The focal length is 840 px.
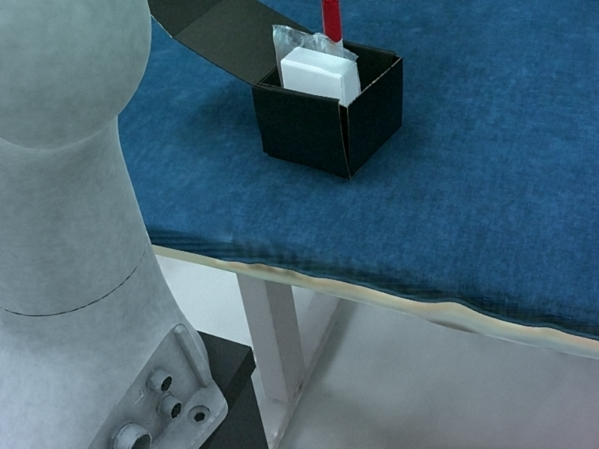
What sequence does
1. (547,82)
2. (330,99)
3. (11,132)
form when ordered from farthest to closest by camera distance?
(547,82) > (330,99) > (11,132)

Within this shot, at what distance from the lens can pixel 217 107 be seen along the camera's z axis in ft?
3.064

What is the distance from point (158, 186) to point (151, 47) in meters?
0.279

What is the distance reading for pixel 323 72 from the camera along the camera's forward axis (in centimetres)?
77.4

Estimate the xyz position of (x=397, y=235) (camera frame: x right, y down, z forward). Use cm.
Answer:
(8.8, 1.0, 75.4)

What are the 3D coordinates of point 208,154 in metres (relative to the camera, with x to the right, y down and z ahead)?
(-0.095, -0.073, 0.873)

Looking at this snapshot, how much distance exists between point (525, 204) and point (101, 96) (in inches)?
19.70

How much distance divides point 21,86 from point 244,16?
1.812ft

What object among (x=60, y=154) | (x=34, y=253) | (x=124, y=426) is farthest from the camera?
(x=124, y=426)

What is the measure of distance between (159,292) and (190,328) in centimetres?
6.8

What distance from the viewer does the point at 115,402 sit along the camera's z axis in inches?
21.18

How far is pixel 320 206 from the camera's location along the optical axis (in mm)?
795

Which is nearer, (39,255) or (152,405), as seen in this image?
(39,255)

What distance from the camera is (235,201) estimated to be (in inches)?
32.02

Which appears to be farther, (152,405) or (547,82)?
(547,82)

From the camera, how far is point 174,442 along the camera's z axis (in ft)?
1.931

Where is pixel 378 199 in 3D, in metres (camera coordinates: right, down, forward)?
(0.075, -0.023, 0.792)

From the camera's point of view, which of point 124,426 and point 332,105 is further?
point 332,105

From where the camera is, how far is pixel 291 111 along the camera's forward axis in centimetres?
79.5

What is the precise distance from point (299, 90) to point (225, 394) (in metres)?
0.319

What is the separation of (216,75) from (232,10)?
0.130 metres

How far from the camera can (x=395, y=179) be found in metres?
0.811

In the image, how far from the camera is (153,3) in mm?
830
